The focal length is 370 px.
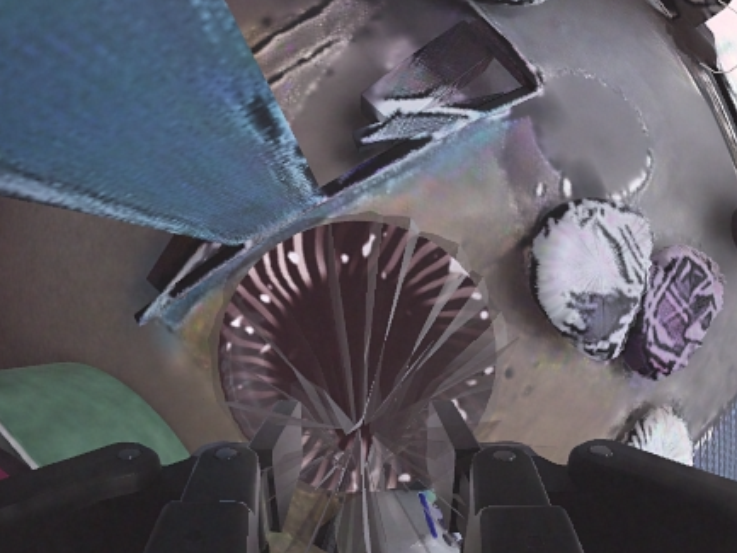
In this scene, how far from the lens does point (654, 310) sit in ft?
1.208

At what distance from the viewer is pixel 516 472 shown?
5.3 cm

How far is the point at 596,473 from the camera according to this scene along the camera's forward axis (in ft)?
0.160

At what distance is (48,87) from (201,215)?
0.529 ft

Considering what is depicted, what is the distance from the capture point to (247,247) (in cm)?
35.5

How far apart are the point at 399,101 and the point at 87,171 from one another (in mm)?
313

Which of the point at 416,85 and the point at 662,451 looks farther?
the point at 662,451

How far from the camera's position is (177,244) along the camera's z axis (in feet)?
1.182

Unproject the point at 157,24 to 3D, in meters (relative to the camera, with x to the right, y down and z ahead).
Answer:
(-0.055, -0.067, 0.072)

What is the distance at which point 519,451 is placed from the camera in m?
0.061

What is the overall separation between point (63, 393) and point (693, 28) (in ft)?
3.453

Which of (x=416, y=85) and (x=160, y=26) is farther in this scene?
(x=416, y=85)

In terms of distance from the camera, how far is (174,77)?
0.316 ft

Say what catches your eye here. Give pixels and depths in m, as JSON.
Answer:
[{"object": "large blue box", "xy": [186, 109], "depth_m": 0.116}]

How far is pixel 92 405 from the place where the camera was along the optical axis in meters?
0.323

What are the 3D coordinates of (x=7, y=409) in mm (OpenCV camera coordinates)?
(-331, 116, 213)

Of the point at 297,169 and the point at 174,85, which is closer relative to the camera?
the point at 174,85

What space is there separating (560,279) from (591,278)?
4.2cm
